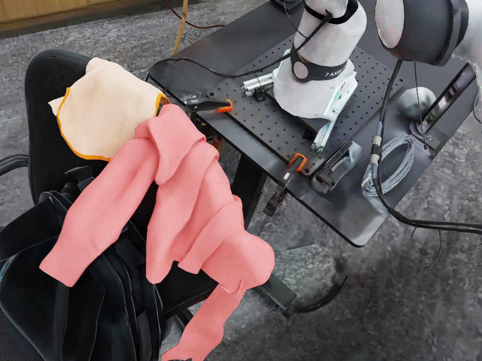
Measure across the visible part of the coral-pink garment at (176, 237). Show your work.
Physical span ~ 28.5 cm
Opposite edges: (96, 177), (245, 290)
Span in the image = sqrt((245 - 96)**2 + (290 - 177)**2) = 187 px
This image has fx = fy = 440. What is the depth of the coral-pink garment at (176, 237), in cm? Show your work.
Depth = focal length * physical span / span in the image = 440 * 28.5 / 187 = 67.1 cm
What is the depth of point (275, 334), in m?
1.50
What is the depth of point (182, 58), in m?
1.00
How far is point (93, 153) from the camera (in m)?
0.76
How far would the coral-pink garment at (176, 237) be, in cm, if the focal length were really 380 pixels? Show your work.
Depth = focal length * physical span / span in the image = 380 * 28.5 / 187 = 57.9 cm
